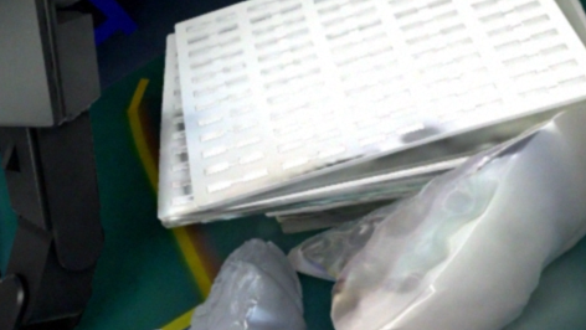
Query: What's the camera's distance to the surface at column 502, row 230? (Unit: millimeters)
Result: Looking through the camera, the surface at column 502, row 230 is about 354 millimeters away.
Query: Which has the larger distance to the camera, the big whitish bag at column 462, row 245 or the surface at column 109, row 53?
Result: From the camera's viewpoint, the farther of the big whitish bag at column 462, row 245 and the surface at column 109, row 53 is the surface at column 109, row 53.
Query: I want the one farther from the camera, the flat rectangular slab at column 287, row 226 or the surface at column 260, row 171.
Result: As for the flat rectangular slab at column 287, row 226 and the surface at column 260, row 171, the farther away is the flat rectangular slab at column 287, row 226.
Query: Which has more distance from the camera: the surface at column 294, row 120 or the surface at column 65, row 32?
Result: For the surface at column 65, row 32 versus the surface at column 294, row 120, the deeper object is the surface at column 294, row 120.
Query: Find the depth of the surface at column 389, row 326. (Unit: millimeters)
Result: The range from the camera to the surface at column 389, row 326 is 335 millimeters.
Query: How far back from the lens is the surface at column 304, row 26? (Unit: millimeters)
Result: In camera coordinates, the surface at column 304, row 26 has a depth of 559 millimeters.
